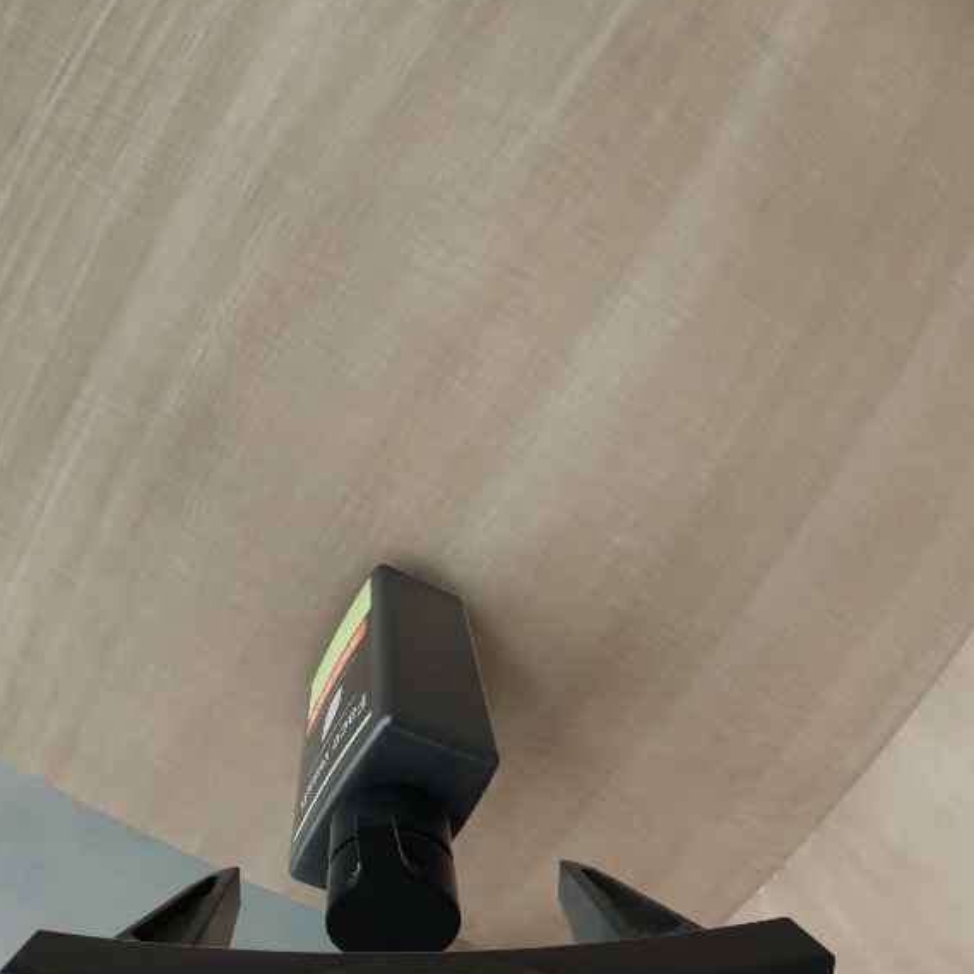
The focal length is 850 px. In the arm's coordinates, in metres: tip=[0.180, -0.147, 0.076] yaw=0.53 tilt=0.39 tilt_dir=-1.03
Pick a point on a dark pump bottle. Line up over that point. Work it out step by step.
Dark pump bottle: at (391, 724)
Where the gripper would land: (399, 863)
Error right in the image ≈ -0.002 m
Error up in the image ≈ 0.026 m
Image right, in the arm's axes = (cos(yaw), sin(yaw)) = (cos(0.53), sin(0.53)) = (0.863, 0.506)
Image up, in the arm's axes = (-sin(yaw), cos(yaw)) = (-0.506, 0.863)
Move = error right * image right + error up * image up = -0.002 * (0.863, 0.506) + 0.026 * (-0.506, 0.863) = (-0.015, 0.021) m
Goal = tip + move = (0.180, -0.147) + (-0.015, 0.021) = (0.165, -0.126) m
Distance to move = sqrt((-0.015)^2 + 0.021^2) = 0.026 m
Already lined up (within 0.02 m)? 0.026 >= 0.02, so no
